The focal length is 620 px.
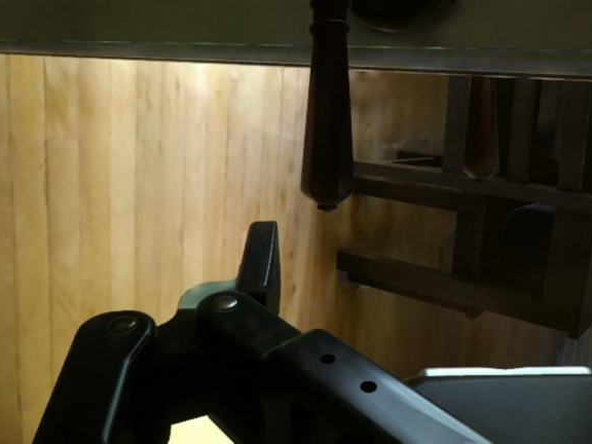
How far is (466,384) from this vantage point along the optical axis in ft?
0.325

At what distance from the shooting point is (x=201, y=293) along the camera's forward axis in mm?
133

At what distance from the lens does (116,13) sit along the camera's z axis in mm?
390

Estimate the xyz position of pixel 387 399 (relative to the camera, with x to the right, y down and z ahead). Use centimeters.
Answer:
(1.3, 2.5, 8.7)

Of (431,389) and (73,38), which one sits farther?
(73,38)

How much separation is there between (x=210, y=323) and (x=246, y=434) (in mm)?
23

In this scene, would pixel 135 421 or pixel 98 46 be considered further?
pixel 98 46

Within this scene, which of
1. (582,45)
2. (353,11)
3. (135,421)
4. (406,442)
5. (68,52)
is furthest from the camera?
(68,52)

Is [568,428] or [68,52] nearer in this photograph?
[568,428]

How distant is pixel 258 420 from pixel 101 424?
0.039 m

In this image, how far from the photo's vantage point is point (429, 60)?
0.266 meters

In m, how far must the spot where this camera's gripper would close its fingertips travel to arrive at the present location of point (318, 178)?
0.060

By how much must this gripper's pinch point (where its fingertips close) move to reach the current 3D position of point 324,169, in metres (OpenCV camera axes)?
(-0.029, -0.021, 0.048)

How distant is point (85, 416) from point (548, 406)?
0.229ft

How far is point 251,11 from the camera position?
0.321 metres

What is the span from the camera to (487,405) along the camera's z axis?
94 mm

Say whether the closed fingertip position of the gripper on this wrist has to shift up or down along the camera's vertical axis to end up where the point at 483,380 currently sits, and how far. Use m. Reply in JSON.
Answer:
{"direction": "down", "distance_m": 0.024}

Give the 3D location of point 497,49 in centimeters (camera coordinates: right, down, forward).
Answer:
(8.1, -6.9, 24.4)

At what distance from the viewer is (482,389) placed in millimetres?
98

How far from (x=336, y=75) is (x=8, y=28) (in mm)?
352

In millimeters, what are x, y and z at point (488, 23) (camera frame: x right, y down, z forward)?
(77, -79, 243)

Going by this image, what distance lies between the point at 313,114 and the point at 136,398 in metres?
0.135

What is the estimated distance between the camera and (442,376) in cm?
10.2

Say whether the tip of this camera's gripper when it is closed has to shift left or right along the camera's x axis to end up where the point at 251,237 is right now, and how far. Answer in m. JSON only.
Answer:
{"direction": "left", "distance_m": 0.050}

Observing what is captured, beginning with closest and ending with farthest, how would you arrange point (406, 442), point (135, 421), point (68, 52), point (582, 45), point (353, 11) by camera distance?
point (406, 442), point (135, 421), point (582, 45), point (353, 11), point (68, 52)

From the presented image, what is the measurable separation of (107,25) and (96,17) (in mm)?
13

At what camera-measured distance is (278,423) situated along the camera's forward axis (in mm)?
103
